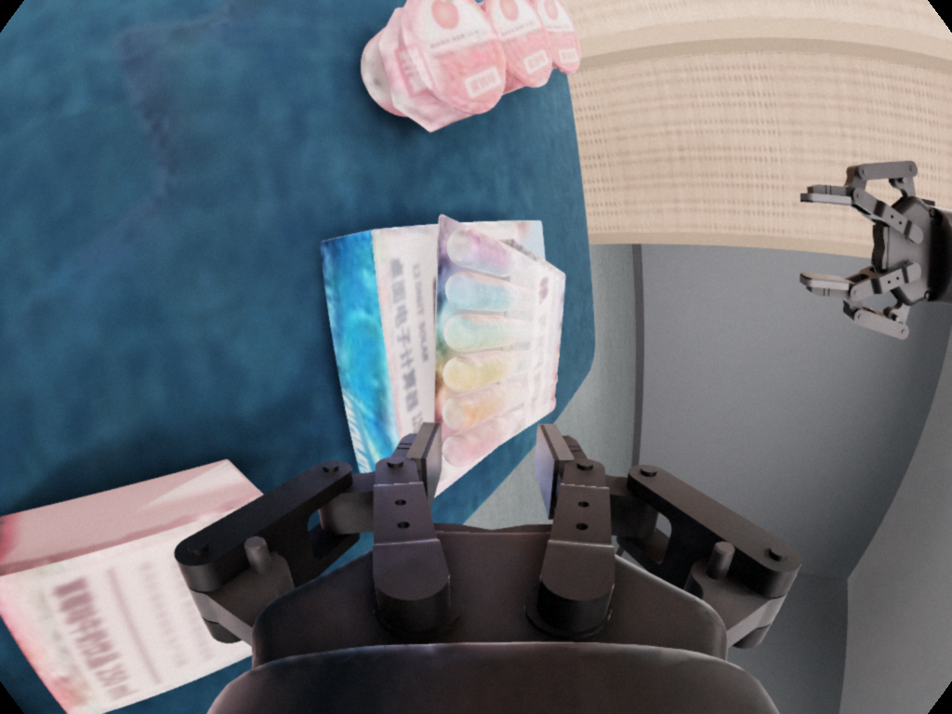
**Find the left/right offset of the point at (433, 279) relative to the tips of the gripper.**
2.4 centimeters to the left

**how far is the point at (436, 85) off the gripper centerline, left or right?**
2.2 centimeters to the left

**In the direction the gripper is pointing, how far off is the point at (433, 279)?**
2.5 centimeters

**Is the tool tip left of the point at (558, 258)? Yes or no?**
yes

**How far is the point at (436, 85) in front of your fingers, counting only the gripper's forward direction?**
1.6 centimeters

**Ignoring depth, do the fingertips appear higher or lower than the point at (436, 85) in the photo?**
lower

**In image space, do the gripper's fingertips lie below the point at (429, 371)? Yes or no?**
yes

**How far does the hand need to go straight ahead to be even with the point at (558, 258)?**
21.3 centimeters

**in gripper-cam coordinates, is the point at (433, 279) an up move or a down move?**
up

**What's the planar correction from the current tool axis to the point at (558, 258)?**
6.4 centimeters to the right / 8.9 centimeters up

